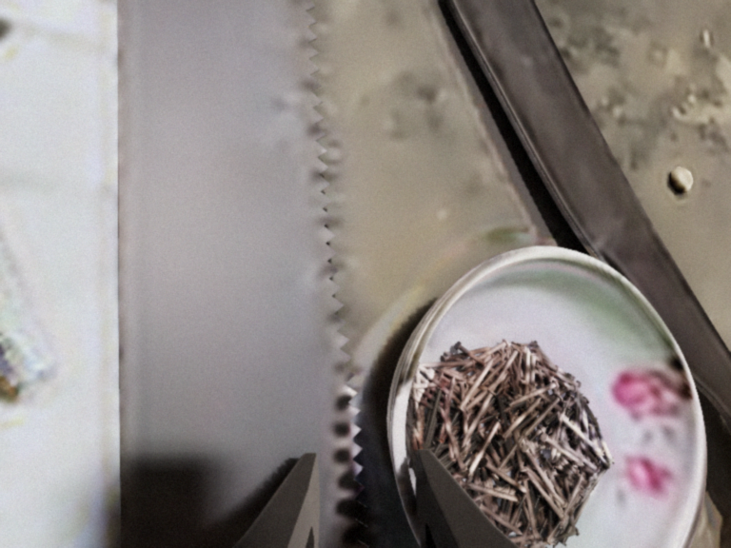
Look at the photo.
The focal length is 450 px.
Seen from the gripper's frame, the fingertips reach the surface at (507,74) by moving 5.2 cm to the right, 8.9 cm up and 9.1 cm forward.
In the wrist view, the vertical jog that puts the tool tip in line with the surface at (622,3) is 12.0 cm up.
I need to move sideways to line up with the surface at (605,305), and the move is 7.7 cm to the right.
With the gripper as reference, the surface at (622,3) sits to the right.
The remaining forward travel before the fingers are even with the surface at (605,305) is 4.7 cm.
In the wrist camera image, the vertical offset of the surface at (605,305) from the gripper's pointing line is 2.0 cm up.
